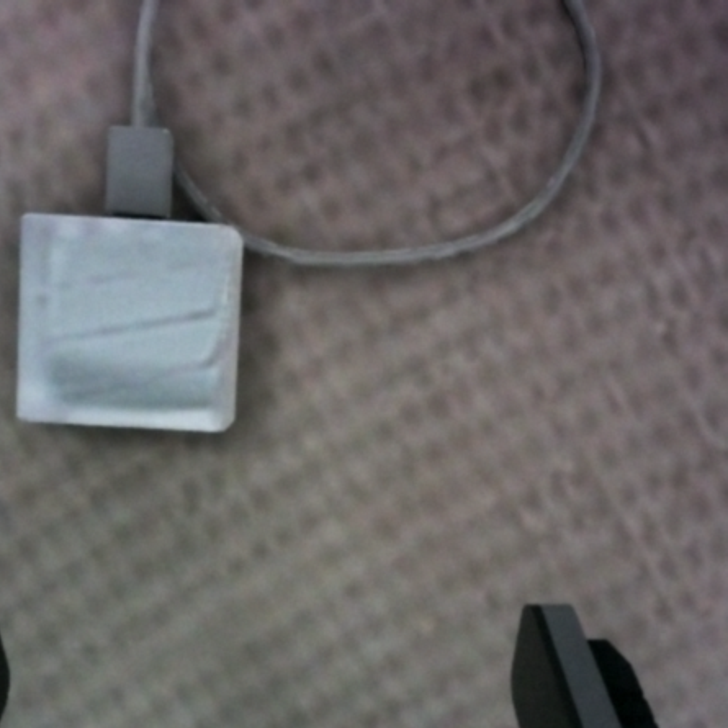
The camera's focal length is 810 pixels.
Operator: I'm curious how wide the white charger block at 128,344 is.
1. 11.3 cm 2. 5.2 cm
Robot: 2.
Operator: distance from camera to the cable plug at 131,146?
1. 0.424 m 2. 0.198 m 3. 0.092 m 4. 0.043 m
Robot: 2.
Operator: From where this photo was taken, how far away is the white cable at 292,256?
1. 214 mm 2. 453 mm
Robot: 1.
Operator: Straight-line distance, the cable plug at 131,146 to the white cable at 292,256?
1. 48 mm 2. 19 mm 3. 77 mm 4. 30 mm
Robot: 1.
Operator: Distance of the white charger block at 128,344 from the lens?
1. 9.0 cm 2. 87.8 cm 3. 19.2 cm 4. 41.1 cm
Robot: 3.
